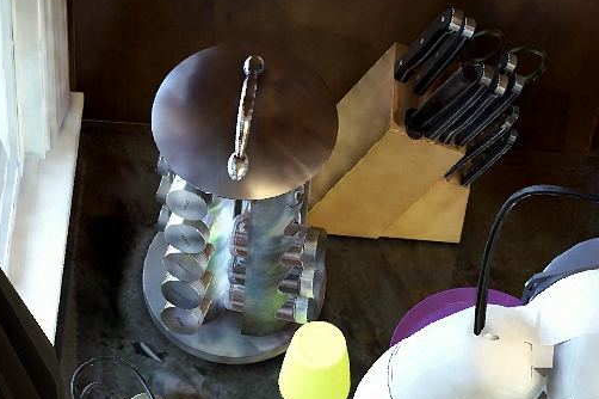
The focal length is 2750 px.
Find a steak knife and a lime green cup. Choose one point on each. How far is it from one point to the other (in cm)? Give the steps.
Steak knife: at (481, 145), depth ≈ 282.5 cm
Lime green cup: at (313, 363), depth ≈ 281.2 cm
Offset across the image ≈ 28.4 cm
Depth offset = 282.5 - 281.2 = 1.3 cm
Distance = √(offset across the image² + depth offset²) = √(28.4² + 1.3²) = 28.4 cm
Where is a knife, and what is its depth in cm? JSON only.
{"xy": [439, 65], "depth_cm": 278.7}
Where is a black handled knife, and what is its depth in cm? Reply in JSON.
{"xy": [449, 115], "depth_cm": 277.6}
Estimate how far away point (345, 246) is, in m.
2.985
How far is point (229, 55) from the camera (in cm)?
269.3
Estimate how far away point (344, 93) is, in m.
2.986
